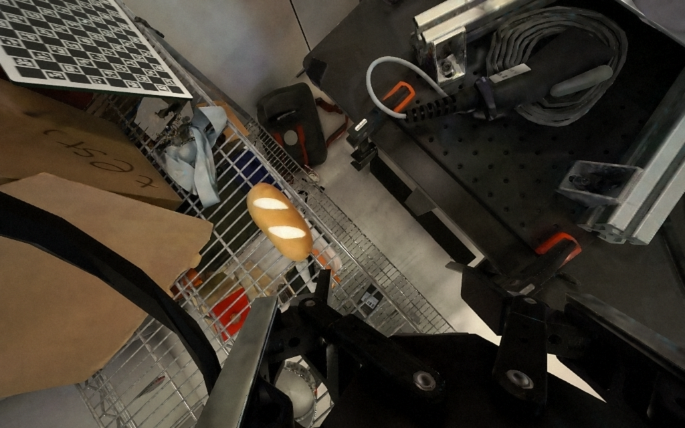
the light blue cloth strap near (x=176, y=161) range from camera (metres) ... 0.406
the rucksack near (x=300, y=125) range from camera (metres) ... 1.049
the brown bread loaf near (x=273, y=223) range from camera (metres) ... 0.325
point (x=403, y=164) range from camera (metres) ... 0.318
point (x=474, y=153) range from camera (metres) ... 0.299
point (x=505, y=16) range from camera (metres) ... 0.283
